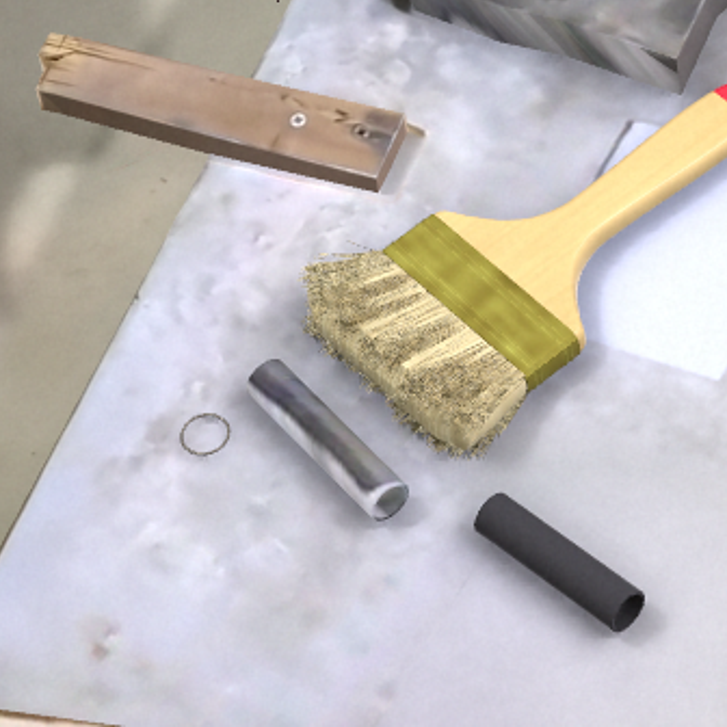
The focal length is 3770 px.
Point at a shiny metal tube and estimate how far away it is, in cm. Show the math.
Pixel: (319, 444)
Edges: (255, 368), (397, 510)
Size in pixels = sqrt((397 - 255)^2 + (510 - 368)^2) = 201 px
Real size: about 7.0 cm
Depth = focal length * real size / size in pixels = 3770 * 7.0 / 201 = 131.3 cm
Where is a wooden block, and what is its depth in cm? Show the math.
Pixel: (230, 130)
Edges: (209, 153), (227, 73)
Size in pixels = sqrt((227 - 209)^2 + (153 - 73)^2) = 82 px
Real size: about 3.0 cm
Depth = focal length * real size / size in pixels = 3770 * 3.0 / 82 = 137.9 cm
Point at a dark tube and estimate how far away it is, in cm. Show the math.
Pixel: (548, 544)
Edges: (482, 506), (635, 616)
Size in pixels = sqrt((635 - 482)^2 + (616 - 506)^2) = 188 px
Real size: about 6.2 cm
Depth = focal length * real size / size in pixels = 3770 * 6.2 / 188 = 124.3 cm
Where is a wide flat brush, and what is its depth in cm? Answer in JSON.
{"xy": [453, 327], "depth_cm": 125.8}
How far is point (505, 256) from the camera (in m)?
1.276
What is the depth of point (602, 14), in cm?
132.7
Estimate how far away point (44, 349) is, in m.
1.426
